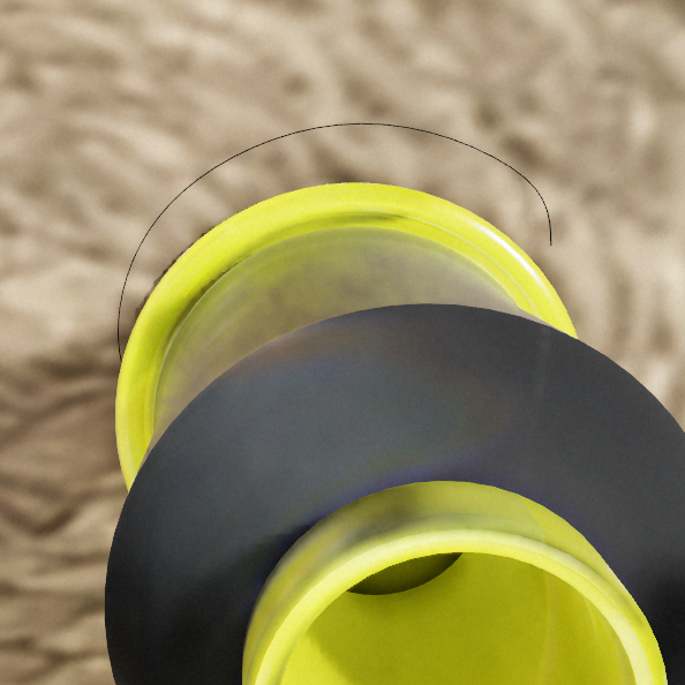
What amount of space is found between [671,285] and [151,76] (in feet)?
0.25

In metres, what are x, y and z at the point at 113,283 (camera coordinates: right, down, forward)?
(-0.031, -0.008, 0.150)

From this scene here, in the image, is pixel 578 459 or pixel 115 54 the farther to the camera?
pixel 115 54

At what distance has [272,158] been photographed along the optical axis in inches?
5.84

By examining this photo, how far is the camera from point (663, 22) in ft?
0.49

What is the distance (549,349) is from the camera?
8.7cm

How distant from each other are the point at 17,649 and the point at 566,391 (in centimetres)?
10.6

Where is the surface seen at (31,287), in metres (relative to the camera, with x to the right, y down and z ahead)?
(-0.043, -0.008, 0.149)

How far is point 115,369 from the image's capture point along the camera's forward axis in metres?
0.15

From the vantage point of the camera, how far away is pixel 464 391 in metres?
0.08

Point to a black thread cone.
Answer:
(324, 593)

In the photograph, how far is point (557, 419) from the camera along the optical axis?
0.274 feet

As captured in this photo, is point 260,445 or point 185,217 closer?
point 260,445

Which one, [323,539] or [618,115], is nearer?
[323,539]

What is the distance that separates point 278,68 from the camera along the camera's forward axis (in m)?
0.15

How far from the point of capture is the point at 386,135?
0.488 feet

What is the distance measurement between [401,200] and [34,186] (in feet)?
0.16

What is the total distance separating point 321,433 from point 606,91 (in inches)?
3.42
